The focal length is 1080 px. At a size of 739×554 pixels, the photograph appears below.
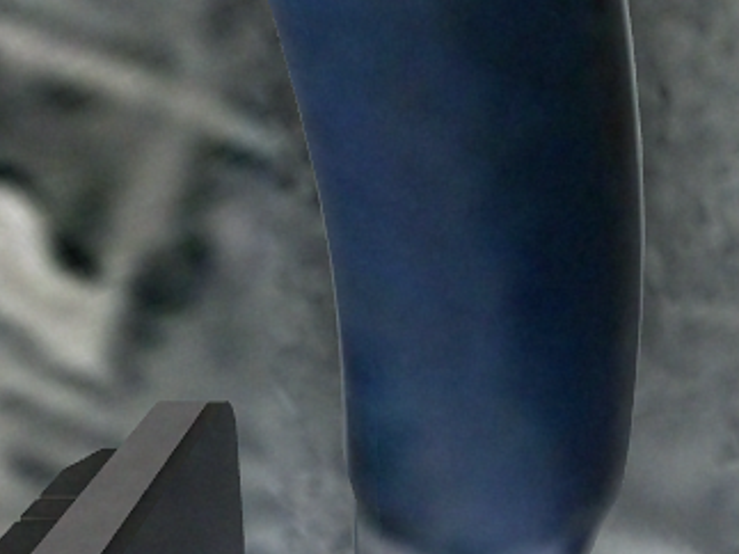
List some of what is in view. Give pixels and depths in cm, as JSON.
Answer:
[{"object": "curved dark blue handle", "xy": [463, 417], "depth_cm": 11.1}]

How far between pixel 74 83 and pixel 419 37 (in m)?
0.051

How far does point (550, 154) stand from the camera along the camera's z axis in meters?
0.098

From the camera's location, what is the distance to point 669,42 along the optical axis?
0.118 metres

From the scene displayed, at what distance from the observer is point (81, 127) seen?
13.0cm

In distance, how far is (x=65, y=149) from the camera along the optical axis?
13.1 centimetres

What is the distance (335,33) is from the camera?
0.095m

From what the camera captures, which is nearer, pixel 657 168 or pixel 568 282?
pixel 568 282

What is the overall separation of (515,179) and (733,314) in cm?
5.1

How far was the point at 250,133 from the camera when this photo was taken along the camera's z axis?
12.8 cm

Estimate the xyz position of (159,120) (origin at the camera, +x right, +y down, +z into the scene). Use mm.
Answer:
(-24, -18, 128)

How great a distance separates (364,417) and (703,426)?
0.052 meters

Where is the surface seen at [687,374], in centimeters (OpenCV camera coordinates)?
(4.2, 1.3, 13.9)

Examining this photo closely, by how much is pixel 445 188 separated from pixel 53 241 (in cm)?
6.0

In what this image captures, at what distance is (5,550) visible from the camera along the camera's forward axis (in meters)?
0.089

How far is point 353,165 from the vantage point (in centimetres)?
10.2
